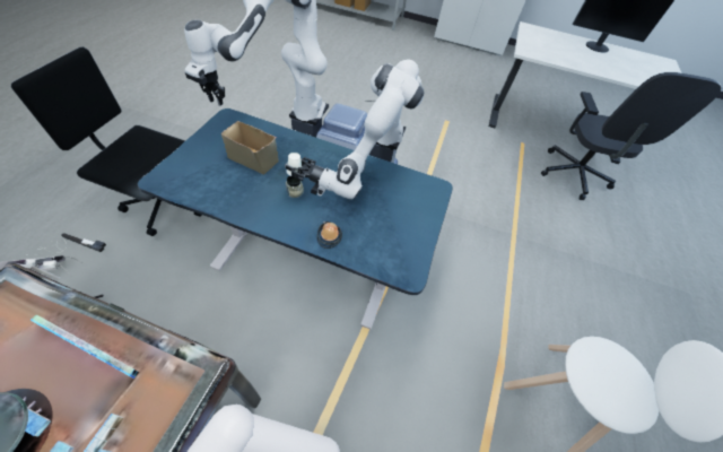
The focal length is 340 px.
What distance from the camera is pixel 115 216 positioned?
2367 millimetres

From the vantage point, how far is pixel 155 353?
1182 mm

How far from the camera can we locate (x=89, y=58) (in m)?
1.867

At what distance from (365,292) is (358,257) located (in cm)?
78.2

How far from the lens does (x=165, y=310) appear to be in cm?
201.3

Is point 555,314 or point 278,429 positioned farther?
point 555,314

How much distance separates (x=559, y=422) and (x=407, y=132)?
8.163ft

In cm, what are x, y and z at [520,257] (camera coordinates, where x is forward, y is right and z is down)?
(249.1, 117.0, 22.9)

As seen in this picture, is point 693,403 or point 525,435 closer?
point 693,403

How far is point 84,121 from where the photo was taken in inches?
76.83

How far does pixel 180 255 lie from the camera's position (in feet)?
7.328

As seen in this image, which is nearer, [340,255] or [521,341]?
[340,255]

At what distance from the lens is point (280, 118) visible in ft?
10.438

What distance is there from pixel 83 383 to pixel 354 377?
47.94 inches

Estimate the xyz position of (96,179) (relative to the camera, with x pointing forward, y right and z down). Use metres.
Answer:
(1.977, -1.550, -0.274)

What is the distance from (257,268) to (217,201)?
0.755 meters

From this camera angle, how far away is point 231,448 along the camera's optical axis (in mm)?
615
